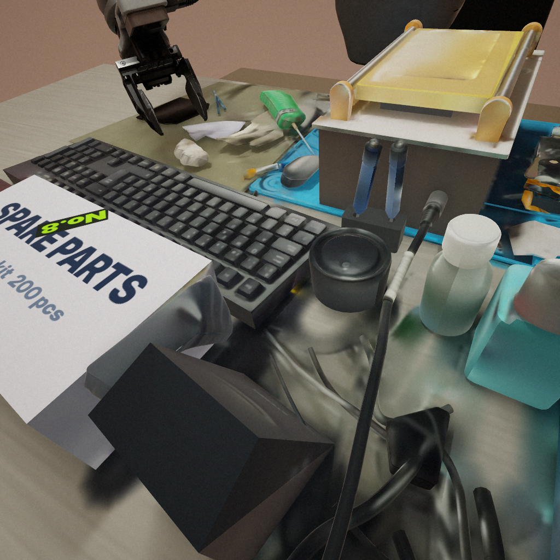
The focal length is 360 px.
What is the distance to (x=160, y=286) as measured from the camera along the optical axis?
225mm

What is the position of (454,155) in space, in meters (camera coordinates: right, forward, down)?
(0.142, 0.289, -0.102)

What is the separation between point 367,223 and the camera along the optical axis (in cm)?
33.0

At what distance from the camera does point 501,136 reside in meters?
0.283

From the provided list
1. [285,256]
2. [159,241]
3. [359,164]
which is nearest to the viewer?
[159,241]

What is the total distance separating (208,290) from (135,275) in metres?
0.050

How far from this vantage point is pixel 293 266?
1.024 feet

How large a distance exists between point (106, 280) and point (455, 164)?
282 millimetres

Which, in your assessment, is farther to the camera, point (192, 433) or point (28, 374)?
point (28, 374)

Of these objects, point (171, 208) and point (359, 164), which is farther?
point (171, 208)

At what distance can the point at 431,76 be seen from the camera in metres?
0.317

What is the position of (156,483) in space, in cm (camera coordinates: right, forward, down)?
(-4.6, 13.2, 7.6)

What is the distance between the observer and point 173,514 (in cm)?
12.5

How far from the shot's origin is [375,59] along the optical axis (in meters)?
0.362

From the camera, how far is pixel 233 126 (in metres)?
0.549

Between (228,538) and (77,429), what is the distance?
0.114 m

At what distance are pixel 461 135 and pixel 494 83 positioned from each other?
0.175ft
